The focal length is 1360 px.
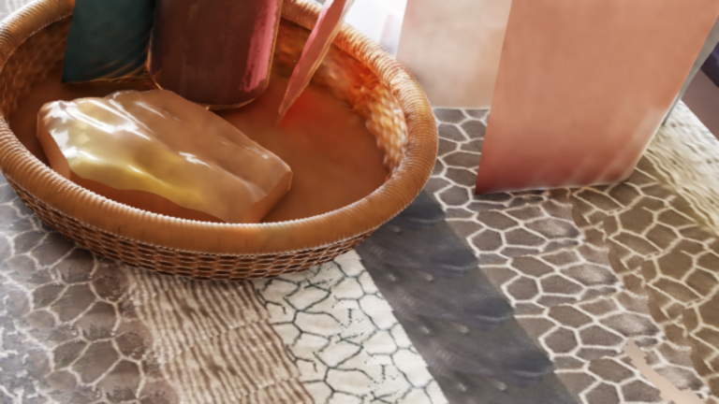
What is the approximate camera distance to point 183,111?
109.0 cm

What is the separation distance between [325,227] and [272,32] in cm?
24.5

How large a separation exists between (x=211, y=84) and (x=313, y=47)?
0.301ft

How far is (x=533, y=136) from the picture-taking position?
1097 millimetres

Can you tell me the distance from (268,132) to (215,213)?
0.165 m

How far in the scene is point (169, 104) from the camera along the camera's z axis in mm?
1095

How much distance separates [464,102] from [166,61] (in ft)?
0.860

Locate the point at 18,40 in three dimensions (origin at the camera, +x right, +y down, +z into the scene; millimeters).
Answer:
(-276, -131, 1102)

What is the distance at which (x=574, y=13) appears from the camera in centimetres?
103.0

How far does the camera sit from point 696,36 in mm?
1092

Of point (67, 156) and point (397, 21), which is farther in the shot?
point (397, 21)

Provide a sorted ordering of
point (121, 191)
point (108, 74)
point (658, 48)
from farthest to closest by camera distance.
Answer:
point (108, 74) → point (658, 48) → point (121, 191)

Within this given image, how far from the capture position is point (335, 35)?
1.153 m

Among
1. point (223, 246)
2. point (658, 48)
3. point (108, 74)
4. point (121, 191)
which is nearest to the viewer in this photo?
point (223, 246)

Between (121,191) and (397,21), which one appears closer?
(121,191)

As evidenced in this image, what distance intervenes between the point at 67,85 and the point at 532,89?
1.281ft

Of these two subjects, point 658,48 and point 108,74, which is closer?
point 658,48

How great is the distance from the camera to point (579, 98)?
1.075 meters

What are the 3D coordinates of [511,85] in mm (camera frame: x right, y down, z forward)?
(119, -91, 1067)

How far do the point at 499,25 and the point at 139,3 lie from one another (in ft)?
0.978

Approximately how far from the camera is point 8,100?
3.607 ft

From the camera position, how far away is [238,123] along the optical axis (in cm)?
115.1

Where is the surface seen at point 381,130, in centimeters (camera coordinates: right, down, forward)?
(1.9, -6.1, 116.9)
